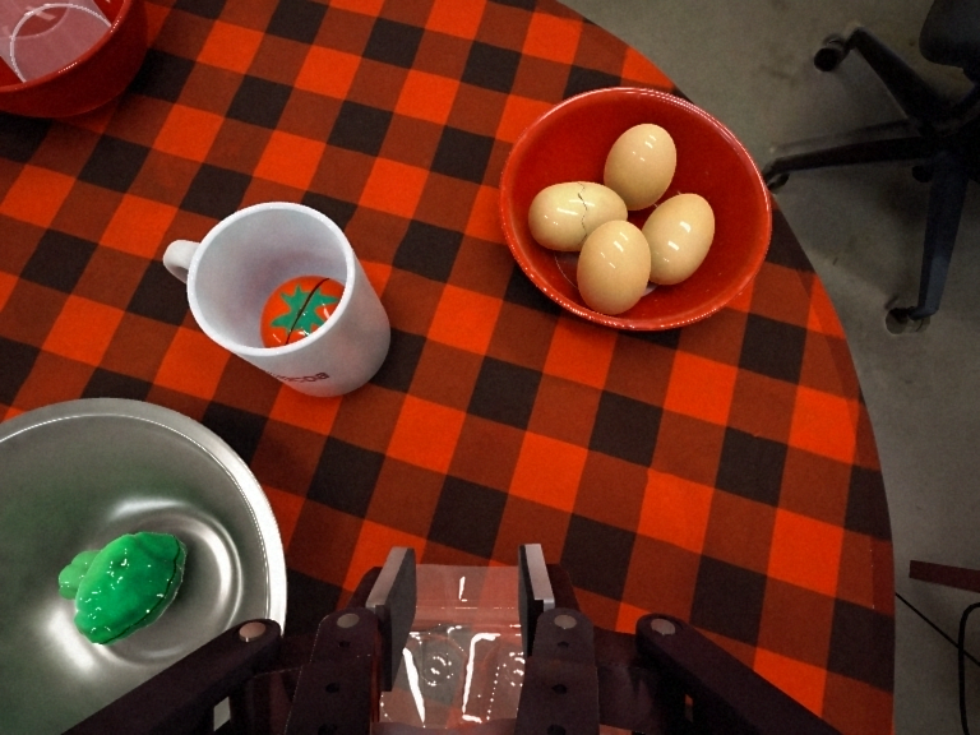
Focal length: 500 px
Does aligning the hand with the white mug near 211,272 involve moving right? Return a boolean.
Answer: False
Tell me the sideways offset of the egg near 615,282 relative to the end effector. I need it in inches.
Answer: Right: 3.2 inches
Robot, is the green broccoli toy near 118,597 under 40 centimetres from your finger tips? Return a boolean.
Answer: True
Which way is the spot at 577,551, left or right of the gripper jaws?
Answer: Right
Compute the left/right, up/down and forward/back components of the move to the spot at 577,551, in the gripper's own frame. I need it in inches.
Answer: Right: 2.4 inches; down: 2.3 inches; forward: 5.7 inches
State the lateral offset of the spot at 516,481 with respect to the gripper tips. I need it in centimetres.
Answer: Right: 2.3 centimetres
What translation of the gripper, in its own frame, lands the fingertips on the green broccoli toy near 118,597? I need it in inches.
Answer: Left: 7.2 inches; down: 2.3 inches; forward: 3.7 inches
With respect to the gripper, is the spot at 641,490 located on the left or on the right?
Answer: Right
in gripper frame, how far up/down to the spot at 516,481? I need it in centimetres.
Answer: Down: 1.8 centimetres
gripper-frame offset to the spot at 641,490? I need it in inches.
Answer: Right: 4.0 inches; down: 0.9 inches; forward: 6.2 inches
